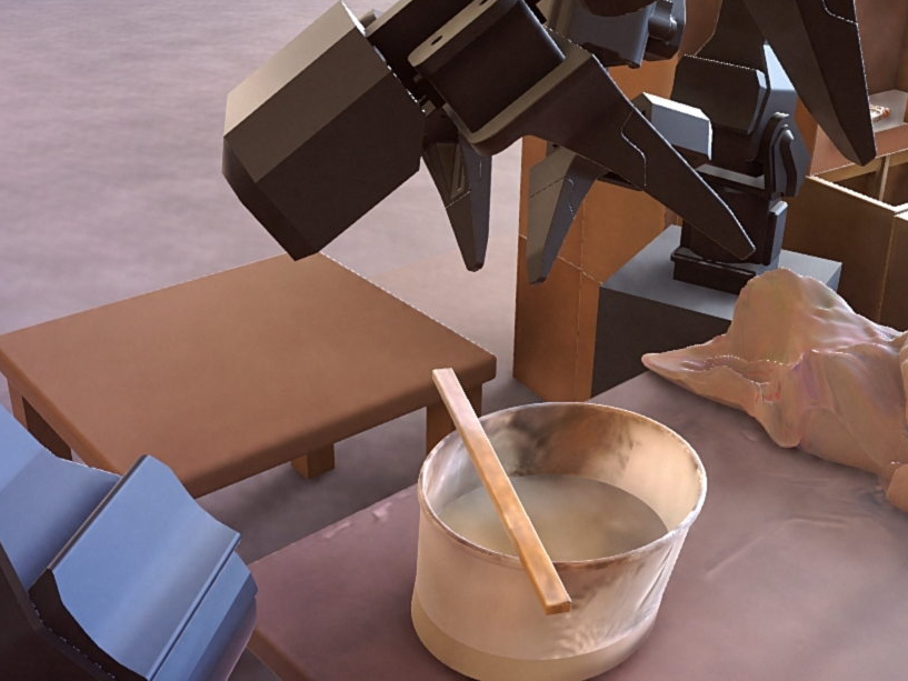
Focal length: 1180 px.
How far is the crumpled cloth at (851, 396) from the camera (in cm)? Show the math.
Physical size: about 8.3 cm
Edges: (820, 457), (889, 327)
Apparent size = sqrt((889 - 820)^2 + (457 - 327)^2) = 147 px
Distance = focal length * physical size / apparent size = 1180 * 8.3 / 147 = 66.6 cm
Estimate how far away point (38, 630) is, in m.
0.31
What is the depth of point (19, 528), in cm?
32.6
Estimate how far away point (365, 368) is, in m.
1.00
